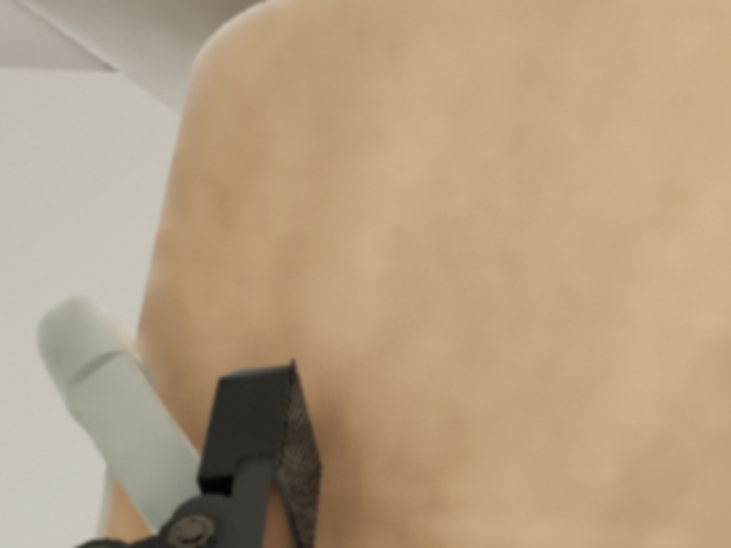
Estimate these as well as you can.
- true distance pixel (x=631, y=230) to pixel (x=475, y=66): 1.1 inches
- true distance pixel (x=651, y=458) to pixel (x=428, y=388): 1.1 inches
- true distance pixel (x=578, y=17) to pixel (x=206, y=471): 2.8 inches
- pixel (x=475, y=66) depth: 7.6 inches
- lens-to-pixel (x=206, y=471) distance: 6.4 inches
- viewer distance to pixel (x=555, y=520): 7.0 inches
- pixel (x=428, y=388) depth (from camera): 7.3 inches
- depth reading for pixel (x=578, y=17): 7.5 inches
